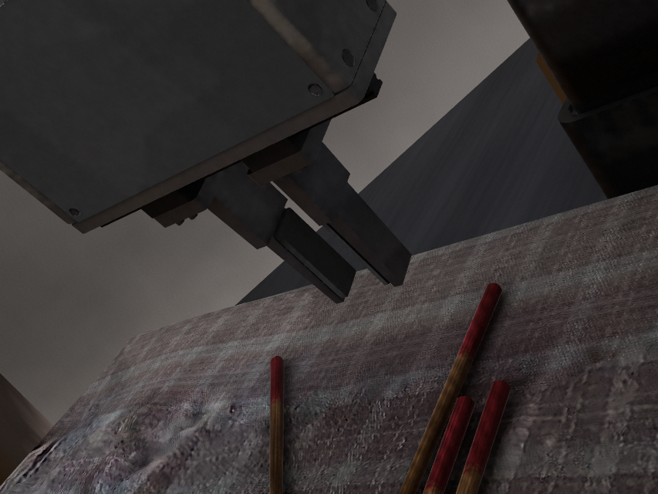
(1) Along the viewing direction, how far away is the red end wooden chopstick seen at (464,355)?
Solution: 15.4 inches
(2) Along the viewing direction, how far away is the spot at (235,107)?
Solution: 11.2 inches
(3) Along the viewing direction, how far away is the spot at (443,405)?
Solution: 14.6 inches
